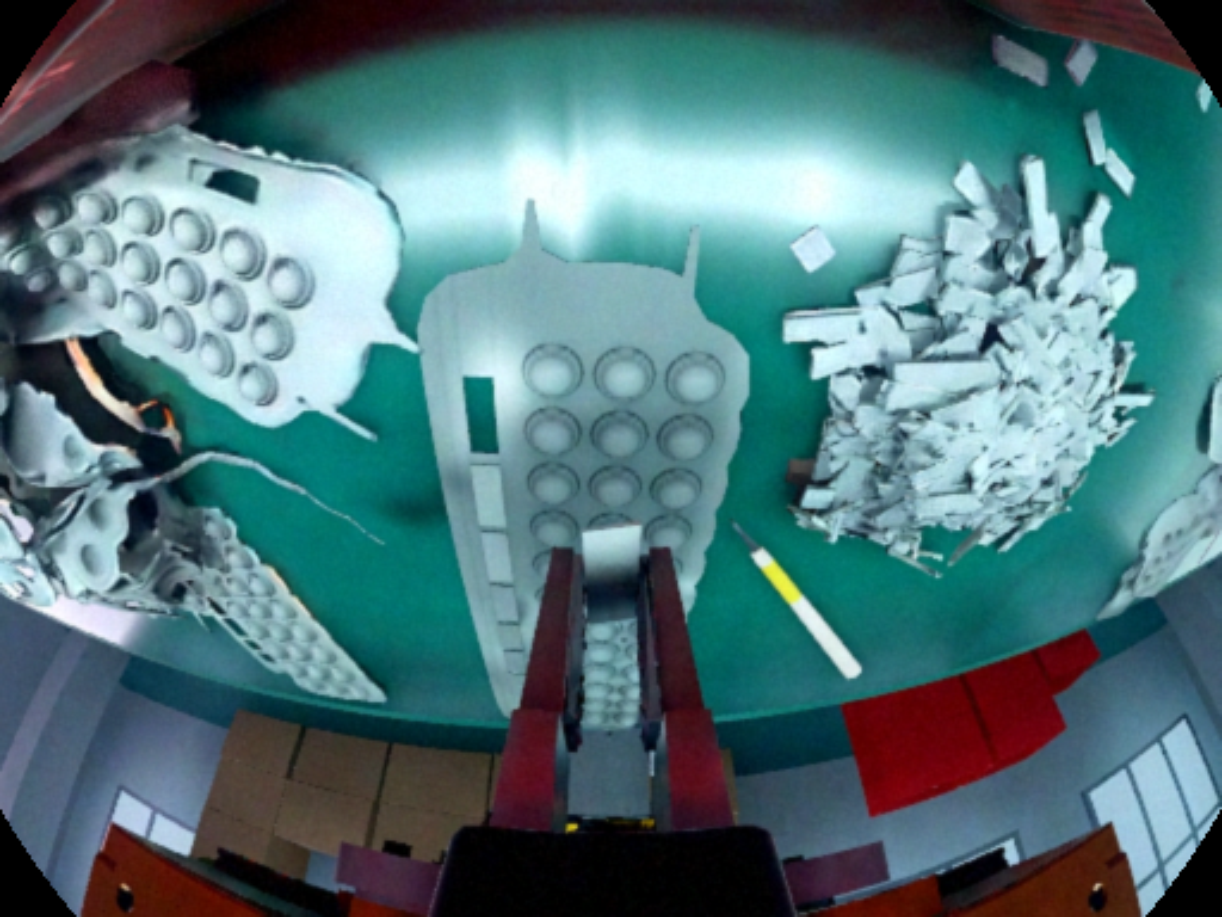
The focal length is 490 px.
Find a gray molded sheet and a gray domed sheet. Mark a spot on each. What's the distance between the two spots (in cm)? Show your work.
Gray molded sheet: at (628, 361), depth ~ 14.9 cm
Gray domed sheet: at (289, 323), depth ~ 13.9 cm
Difference in the image plane ~ 11.9 cm
Depth difference = 14.9 - 13.9 = 1.0 cm
Total distance = sqrt(difference in the image plane**2 + depth difference**2) = sqrt(11.9**2 + 1.0**2) = 11.9 cm
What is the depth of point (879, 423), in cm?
15.3
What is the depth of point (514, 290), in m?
0.138
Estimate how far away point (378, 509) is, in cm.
19.3
